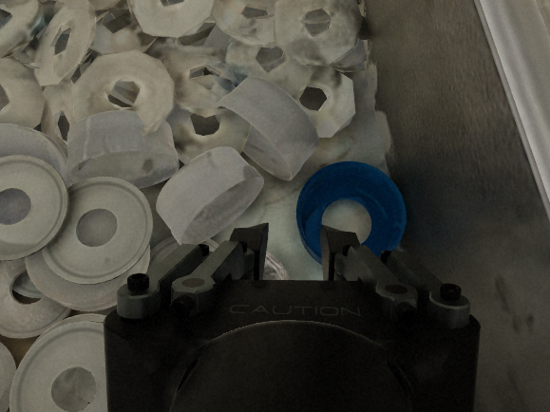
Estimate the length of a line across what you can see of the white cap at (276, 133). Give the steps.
Real size ≈ 5.4 cm
Edge pixels: (233, 90), (304, 161)
Size in pixels = √((304 - 233)² + (161 - 90)²) = 100 px
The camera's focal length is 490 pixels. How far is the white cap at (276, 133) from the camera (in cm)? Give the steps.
Distance from the camera = focal length × real size / size in pixels = 490 × 5.4 / 100 = 26.5 cm
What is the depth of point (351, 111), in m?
0.300
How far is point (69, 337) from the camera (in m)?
0.236
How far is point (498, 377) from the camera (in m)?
0.175
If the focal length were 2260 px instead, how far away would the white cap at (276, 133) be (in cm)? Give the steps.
Distance from the camera = focal length × real size / size in pixels = 2260 × 5.4 / 100 = 122.0 cm
